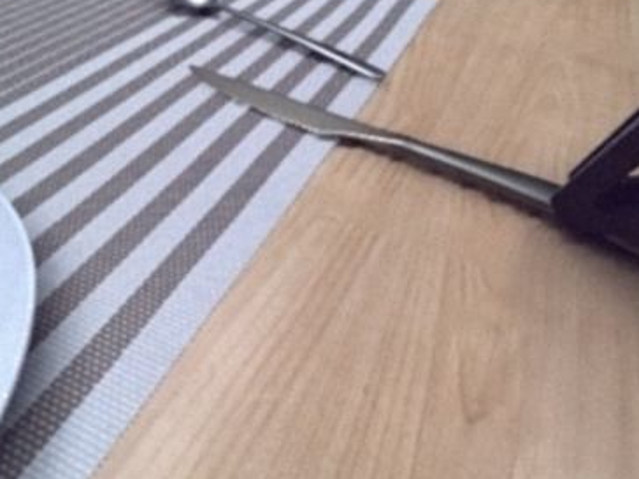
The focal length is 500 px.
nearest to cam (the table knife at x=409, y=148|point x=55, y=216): Point x=55, y=216.
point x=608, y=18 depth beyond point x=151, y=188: 168 mm.
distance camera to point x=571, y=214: 183 mm.
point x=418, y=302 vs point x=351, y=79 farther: Point x=351, y=79.
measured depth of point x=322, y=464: 126 mm.
